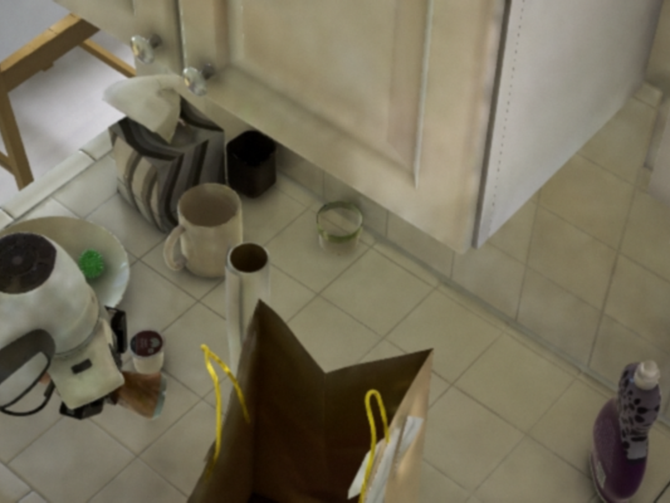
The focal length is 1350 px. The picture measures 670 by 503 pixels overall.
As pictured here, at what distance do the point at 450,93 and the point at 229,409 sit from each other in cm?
37.6

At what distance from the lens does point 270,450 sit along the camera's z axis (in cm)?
151.2

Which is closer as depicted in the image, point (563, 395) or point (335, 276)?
point (563, 395)

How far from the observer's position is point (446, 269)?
1808mm

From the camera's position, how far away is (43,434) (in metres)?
1.650

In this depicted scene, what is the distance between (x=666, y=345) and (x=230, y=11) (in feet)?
2.247

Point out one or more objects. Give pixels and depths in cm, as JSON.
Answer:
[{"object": "green spiky ball", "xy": [87, 262], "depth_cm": 178.1}, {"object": "purple dish soap bottle", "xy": [612, 468], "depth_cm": 153.5}, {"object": "black container", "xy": [252, 161], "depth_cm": 195.3}, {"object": "paper bag", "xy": [263, 447], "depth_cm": 151.5}, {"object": "can", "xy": [130, 396], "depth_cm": 155.1}, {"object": "mug", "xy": [197, 206], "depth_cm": 181.6}]

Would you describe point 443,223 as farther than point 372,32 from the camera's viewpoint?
Yes

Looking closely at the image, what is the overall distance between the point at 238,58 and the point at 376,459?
1.301 ft

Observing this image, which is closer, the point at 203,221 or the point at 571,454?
the point at 571,454

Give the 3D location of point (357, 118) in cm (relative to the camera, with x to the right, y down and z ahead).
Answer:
(2.0, -11.8, 120.2)

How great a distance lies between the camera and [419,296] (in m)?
1.802

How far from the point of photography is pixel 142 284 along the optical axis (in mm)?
1805

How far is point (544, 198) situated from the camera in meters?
1.588

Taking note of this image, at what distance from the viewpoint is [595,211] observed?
1.543 meters

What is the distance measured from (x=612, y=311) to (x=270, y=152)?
55.4 cm

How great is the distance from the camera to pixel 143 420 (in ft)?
5.462

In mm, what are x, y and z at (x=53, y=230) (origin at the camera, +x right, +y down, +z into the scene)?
(-383, -28, 1840)
